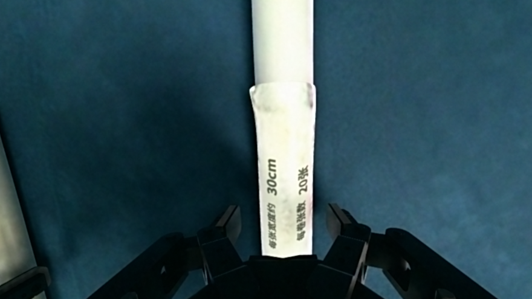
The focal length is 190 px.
(1) Along the approach axis only, how far from the fingertips to the point at (189, 93)? Tell me briefly.
Solution: 2.0 centimetres from the fingertips.
(2) Along the approach axis only, how far from the fingertips to the point at (69, 298)? Tell me briefly.
Solution: 2.1 centimetres from the fingertips.
(3) Along the approach axis only, how far from the fingertips to the point at (470, 26)? Tell me briefly.
Solution: 1.9 centimetres from the fingertips.
